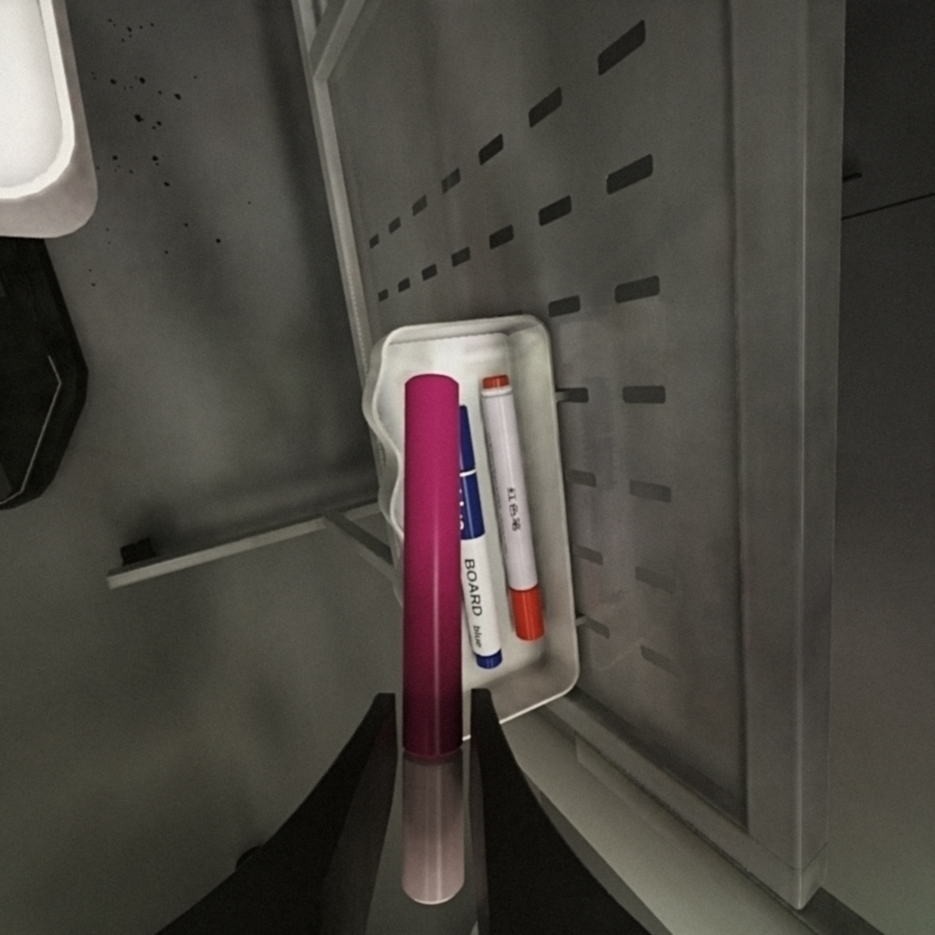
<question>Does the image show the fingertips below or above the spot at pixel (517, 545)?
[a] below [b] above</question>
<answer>[a]</answer>
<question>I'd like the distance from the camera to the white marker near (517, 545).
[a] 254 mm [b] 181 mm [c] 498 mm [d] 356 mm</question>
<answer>[a]</answer>
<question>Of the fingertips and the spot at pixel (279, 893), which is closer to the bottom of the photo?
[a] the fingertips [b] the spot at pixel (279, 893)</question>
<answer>[b]</answer>
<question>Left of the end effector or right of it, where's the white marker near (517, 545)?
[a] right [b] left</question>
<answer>[a]</answer>
